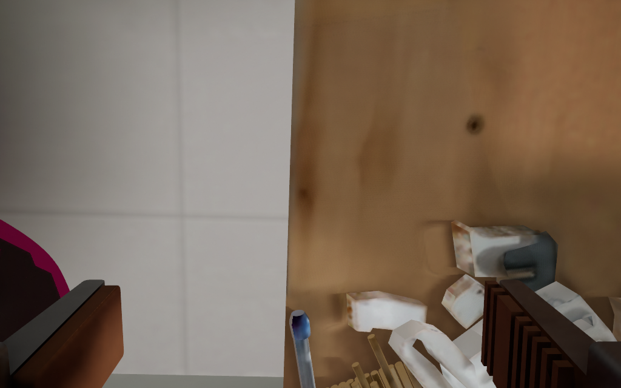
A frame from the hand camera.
In this image, the depth of the chunky foam offcut at x=460, y=298 is roughly 0.33m.
From the clear ballpoint pen at x=303, y=365 to the chunky foam offcut at x=460, y=298 it is 0.09m.
Measured from the camera, the white foam offcut at x=376, y=310 is 0.33m away.
In this image, the depth of the bamboo skewer at x=379, y=357 is roughly 0.34m.
The depth of the clear ballpoint pen at x=303, y=365 is 0.34m.
A string stretched from the white foam offcut at x=376, y=310 to the bamboo skewer at x=379, y=357 would measure 0.03m.
